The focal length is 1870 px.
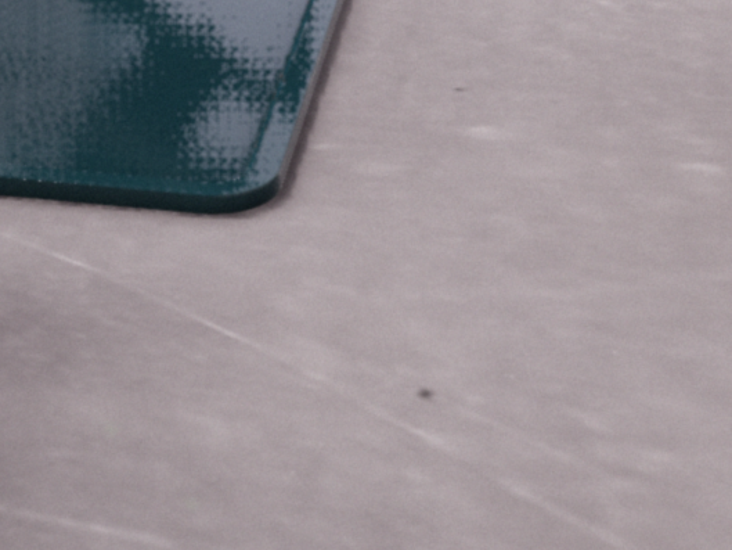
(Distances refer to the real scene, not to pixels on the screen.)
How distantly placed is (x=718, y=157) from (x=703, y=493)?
22.0 cm

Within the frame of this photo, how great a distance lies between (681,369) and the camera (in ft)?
1.874

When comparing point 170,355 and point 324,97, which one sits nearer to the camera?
point 170,355

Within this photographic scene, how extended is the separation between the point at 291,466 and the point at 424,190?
177 millimetres

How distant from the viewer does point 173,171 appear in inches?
26.23

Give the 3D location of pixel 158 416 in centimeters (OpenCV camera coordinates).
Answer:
(-5.9, 4.0, 53.7)

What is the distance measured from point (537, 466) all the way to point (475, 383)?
45mm

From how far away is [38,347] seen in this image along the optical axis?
566mm

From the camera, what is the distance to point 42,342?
56.9 cm

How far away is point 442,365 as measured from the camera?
56.7 centimetres

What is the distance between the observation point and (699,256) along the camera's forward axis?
635 mm

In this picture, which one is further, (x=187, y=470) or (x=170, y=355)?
(x=170, y=355)

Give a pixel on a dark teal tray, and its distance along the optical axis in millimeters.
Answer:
[105, 56], 752 millimeters

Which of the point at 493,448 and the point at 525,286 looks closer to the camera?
the point at 493,448

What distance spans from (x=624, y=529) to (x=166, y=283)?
181 mm

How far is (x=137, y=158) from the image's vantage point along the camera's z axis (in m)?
0.674

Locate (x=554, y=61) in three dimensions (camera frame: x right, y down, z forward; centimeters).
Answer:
(7.8, -8.9, 77.8)

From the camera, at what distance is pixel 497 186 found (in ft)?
2.213
